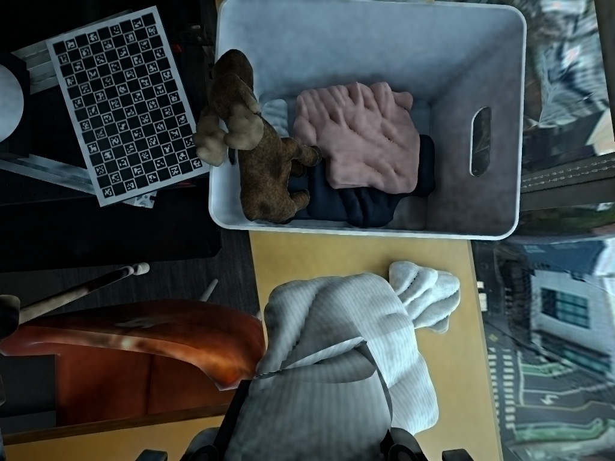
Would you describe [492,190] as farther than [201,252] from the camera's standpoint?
No

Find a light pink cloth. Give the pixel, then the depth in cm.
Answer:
[366,129], 31.0 cm

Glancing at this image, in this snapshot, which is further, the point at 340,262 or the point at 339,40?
the point at 340,262

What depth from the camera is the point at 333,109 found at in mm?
308

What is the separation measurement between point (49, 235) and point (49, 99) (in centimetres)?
27.0

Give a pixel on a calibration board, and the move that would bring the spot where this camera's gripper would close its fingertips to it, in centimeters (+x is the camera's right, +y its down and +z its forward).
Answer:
[120,55], offset (-32.0, -40.7, 19.1)

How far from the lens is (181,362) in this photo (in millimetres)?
688

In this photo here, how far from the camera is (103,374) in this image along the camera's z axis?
0.583m

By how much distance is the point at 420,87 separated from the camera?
34.6 cm

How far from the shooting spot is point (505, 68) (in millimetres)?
244

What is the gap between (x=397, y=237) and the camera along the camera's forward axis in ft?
1.259

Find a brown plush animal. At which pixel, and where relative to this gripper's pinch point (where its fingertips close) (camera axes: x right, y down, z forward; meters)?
(234, 78), offset (-0.071, -0.258, 0.058)

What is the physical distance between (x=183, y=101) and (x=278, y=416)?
436 millimetres

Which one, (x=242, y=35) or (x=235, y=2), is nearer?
(x=235, y=2)

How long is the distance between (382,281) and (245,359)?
1.377ft

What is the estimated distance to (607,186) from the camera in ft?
0.747

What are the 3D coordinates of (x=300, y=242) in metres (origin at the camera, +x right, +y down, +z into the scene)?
(-0.014, 0.025, 0.385)

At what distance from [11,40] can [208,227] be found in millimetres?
563

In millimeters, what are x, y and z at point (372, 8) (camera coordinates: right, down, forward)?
(82, -281, 233)

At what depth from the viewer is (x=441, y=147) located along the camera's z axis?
347 mm
